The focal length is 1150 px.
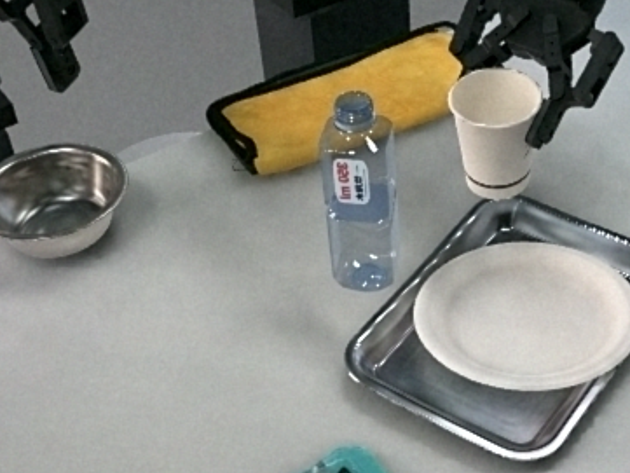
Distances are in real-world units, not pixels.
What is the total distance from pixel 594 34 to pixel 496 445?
32.9 centimetres

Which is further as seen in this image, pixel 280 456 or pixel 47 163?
pixel 47 163

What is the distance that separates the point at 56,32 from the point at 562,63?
0.404 meters

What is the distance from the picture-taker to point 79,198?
43.25 inches

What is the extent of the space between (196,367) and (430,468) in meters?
0.211

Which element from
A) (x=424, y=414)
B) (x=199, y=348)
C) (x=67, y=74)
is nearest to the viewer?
(x=67, y=74)

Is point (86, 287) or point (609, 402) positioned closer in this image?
point (609, 402)

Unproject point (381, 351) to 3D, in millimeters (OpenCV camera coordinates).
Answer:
(53, 91, 910)

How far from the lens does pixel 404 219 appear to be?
40.89 inches

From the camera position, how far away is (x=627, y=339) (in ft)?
2.842

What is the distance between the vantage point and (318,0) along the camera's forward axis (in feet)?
4.374

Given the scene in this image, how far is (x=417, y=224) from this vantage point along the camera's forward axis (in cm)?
103.1

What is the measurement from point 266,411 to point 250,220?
22.8cm

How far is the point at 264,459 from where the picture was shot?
84.9 centimetres

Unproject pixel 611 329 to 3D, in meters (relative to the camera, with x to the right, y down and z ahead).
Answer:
(0.234, 0.073, 0.891)

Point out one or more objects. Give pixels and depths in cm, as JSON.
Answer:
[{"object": "white plate", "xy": [527, 290], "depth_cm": 94.5}, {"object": "steel bowl", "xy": [39, 217], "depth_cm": 108.7}, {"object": "plastic bottle", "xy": [365, 185], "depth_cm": 88.5}, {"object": "white paper cup", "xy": [489, 149], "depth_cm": 89.3}]

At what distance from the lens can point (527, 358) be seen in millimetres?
880

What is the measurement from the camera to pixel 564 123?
112.8cm
